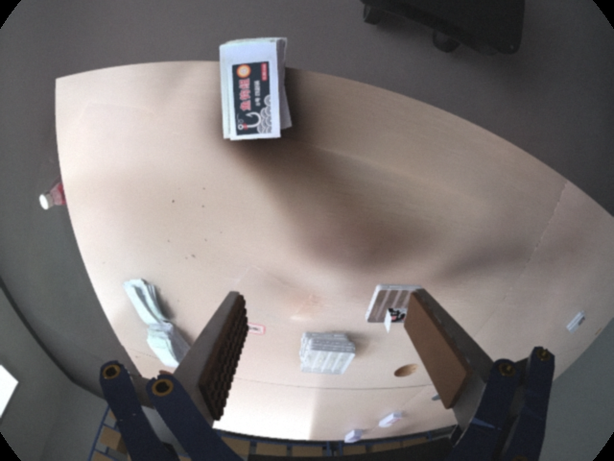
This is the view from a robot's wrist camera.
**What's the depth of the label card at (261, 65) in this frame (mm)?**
168 mm from the camera.

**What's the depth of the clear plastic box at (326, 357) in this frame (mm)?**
321 mm from the camera.

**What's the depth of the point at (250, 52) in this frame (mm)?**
163 mm from the camera.

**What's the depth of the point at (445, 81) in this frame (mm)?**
781 mm from the camera.

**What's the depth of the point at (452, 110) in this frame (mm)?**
841 mm from the camera.

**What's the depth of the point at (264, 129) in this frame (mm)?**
194 mm from the camera.

